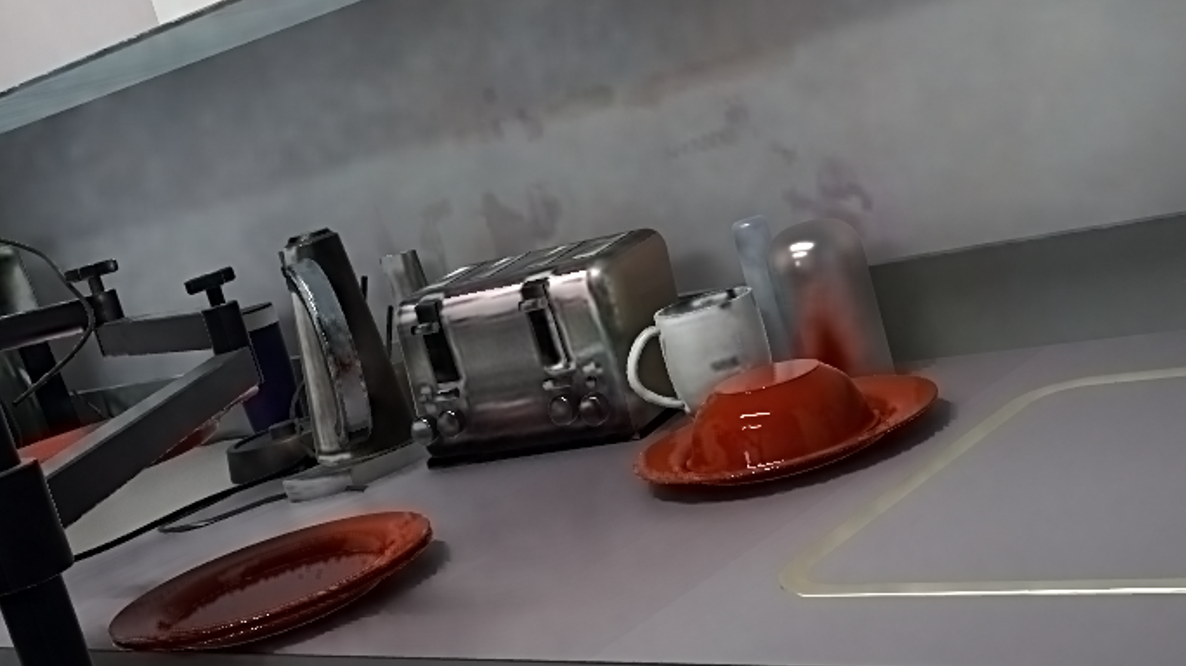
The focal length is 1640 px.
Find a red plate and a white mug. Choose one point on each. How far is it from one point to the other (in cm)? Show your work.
Red plate: at (276, 592), depth ≈ 131.5 cm
White mug: at (723, 330), depth ≈ 149.5 cm
Offset in the image plane ≈ 41.7 cm
Depth offset = 149.5 - 131.5 = 18.0 cm
Straight-line distance = √(offset in the image plane² + depth offset²) = √(41.7² + 18.0²) = 45.4 cm
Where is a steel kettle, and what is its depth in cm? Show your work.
Position in the image: (338, 351)
Opposite edges: (325, 227), (369, 457)
Apparent size = √((369 - 325)² + (457 - 227)²) = 234 px
Physical size ≈ 24.5 cm
Distance from the camera = focal length × physical size / apparent size = 1640 × 24.5 / 234 = 171.7 cm
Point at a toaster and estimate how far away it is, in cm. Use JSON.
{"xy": [531, 373], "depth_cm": 159.3}
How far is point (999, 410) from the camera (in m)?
1.301
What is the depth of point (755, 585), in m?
1.049
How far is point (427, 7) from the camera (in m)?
1.837
